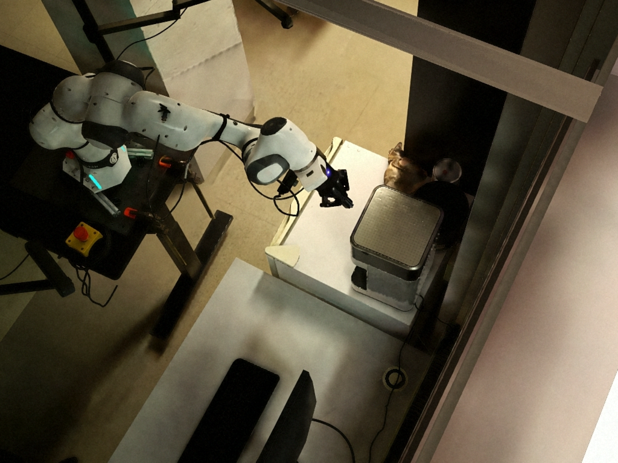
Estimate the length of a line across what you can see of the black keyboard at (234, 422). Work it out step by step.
Actual size ~ 16.2 cm
Edges: (207, 407), (252, 432)
Size in the image = sqrt((252 - 207)**2 + (432 - 407)**2) = 51 px
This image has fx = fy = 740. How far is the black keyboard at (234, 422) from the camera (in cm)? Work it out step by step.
Distance from the camera = focal length * actual size / size in the image = 740 * 16.2 / 51 = 235.1 cm
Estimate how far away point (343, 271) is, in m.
2.27
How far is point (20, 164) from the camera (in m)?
2.45
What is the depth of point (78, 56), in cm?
286.3
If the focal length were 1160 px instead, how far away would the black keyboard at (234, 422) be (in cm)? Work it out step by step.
Distance from the camera = focal length * actual size / size in the image = 1160 * 16.2 / 51 = 368.5 cm
